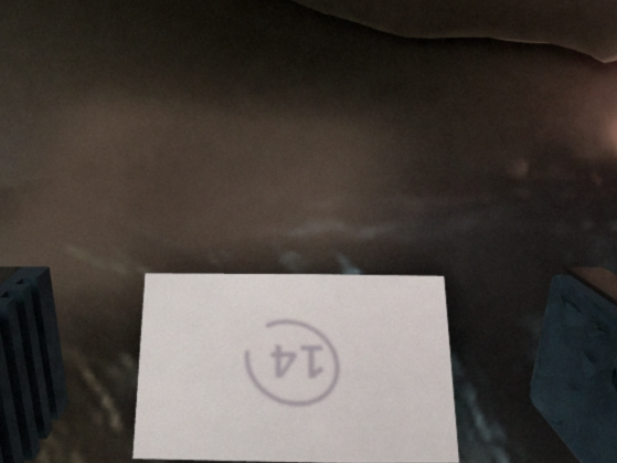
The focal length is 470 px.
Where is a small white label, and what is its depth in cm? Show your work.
Pixel: (250, 353)
Opposite edges: (139, 367), (451, 369)
Span in the image = sqrt((451 - 139)^2 + (369 - 367)^2) = 312 px
Actual span: about 6.0 cm
Depth = focal length * actual span / span in the image = 470 * 6.0 / 312 = 9.0 cm
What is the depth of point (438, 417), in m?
0.087
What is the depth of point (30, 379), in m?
0.066
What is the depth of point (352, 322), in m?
0.090
